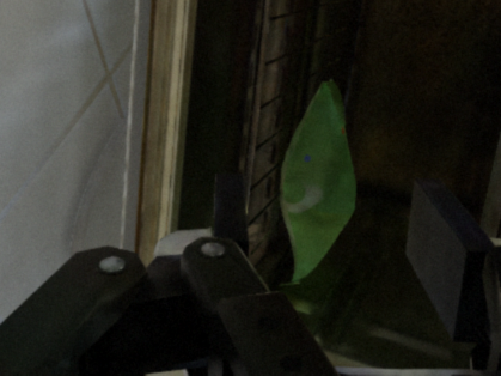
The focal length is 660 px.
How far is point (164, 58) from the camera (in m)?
0.283
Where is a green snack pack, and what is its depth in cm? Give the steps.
Location: (331, 199)
Endpoints: (318, 91), (318, 264)
Apparent size = 264 − 91 = 173 px
Real size ≈ 8.8 cm
Distance from the camera = focal length × real size / apparent size = 660 × 8.8 / 173 = 33.6 cm
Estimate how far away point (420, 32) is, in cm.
45.0
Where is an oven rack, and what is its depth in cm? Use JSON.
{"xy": [258, 88], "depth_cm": 28.7}
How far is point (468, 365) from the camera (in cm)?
31.0
